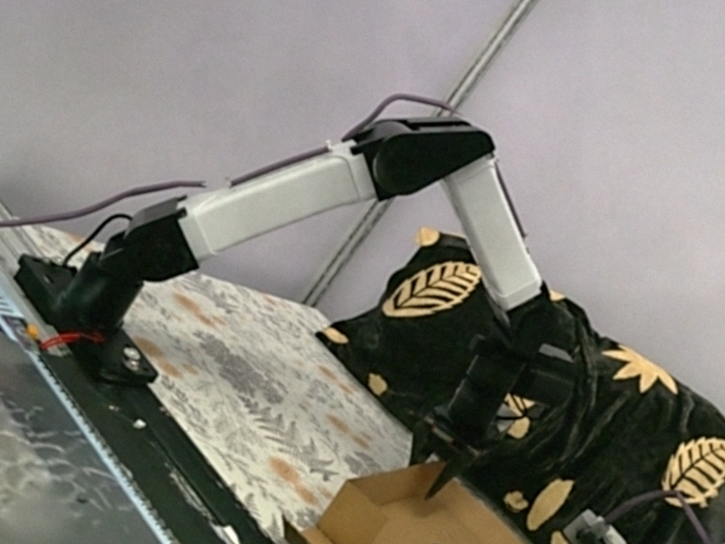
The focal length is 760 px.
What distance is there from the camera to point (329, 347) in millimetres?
1342

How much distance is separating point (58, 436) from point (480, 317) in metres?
0.757

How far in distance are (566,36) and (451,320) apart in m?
0.618

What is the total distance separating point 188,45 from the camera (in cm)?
108.0

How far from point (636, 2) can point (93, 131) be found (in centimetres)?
97.4

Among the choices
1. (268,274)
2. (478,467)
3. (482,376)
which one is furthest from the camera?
(268,274)

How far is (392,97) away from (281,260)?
29.64 inches

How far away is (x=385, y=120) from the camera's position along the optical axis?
2.722 feet

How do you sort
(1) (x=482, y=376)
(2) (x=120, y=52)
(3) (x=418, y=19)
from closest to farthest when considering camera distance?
(1) (x=482, y=376) < (2) (x=120, y=52) < (3) (x=418, y=19)

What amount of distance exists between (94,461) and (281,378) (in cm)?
46.5

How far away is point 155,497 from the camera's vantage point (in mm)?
621

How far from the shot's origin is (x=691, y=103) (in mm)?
1317

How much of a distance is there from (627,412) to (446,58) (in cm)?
75.1

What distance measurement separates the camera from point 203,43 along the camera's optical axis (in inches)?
43.05

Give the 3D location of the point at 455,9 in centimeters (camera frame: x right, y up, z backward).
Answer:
(16.7, 46.7, -140.4)

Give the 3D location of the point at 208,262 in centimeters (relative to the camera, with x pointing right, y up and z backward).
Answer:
(-27.2, 1.4, -135.8)

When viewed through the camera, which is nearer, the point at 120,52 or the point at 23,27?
the point at 23,27

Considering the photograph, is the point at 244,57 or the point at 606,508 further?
the point at 244,57

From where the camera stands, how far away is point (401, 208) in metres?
1.563

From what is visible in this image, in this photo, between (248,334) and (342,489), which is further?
(248,334)

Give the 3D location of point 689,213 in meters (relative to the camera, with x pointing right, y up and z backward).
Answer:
(0.551, 0.097, -1.277)

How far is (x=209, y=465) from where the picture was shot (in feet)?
2.395

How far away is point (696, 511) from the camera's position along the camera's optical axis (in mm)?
1023
